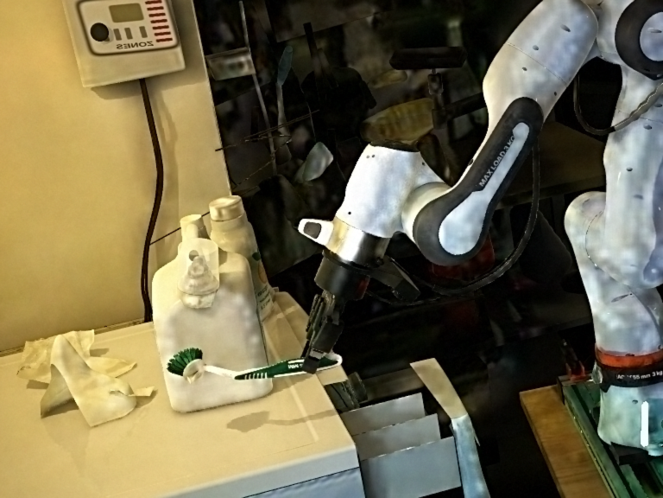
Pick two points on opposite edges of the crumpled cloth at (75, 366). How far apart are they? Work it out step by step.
True size ≈ 15.9 cm
Edges: (56, 335), (109, 420)
Apparent size = √((109 - 56)² + (420 - 335)²) = 100 px
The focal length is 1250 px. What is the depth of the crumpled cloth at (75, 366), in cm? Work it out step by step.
Distance from the camera = focal length · true size / apparent size = 1250 · 15.9 / 100 = 198.8 cm
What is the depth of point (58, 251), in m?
2.413
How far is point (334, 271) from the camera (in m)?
1.785
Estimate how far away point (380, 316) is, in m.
2.878
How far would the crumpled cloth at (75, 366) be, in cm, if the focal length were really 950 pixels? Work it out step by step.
Distance from the camera = focal length · true size / apparent size = 950 · 15.9 / 100 = 151.1 cm
